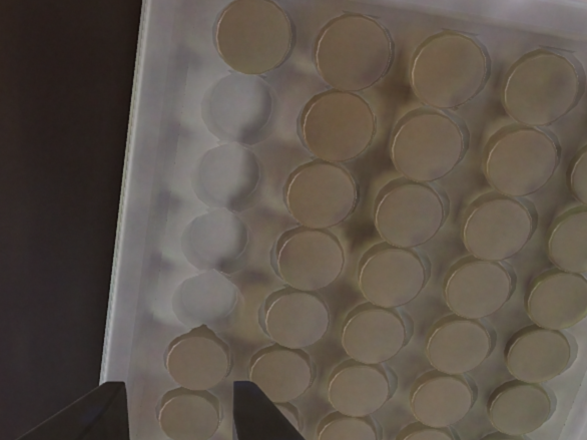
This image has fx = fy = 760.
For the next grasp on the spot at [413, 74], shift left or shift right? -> I'd say right.
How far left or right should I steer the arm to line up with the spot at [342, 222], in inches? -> 1.0 in to the right or so.
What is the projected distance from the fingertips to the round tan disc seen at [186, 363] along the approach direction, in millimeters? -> 25 mm forward.
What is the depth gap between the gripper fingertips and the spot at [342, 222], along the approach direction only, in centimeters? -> I'd say 2.7 cm.
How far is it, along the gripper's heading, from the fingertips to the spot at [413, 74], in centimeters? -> It's 2.6 cm.
